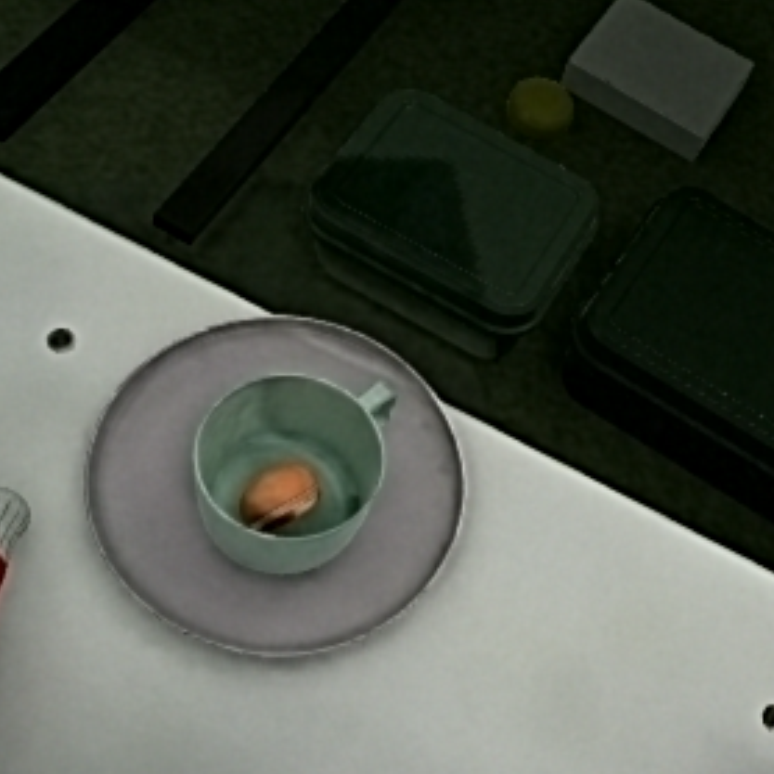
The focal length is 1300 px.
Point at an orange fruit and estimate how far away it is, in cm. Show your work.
Pixel: (285, 485)
Opposite edges: (243, 520), (314, 473)
Apparent size = √((314 - 243)² + (520 - 473)²) = 85 px
True size ≈ 5.7 cm
Depth = focal length × true size / apparent size = 1300 × 5.7 / 85 = 87.2 cm
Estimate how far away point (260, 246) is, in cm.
175.1
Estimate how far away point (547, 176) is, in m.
1.718
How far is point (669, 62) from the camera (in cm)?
200.8
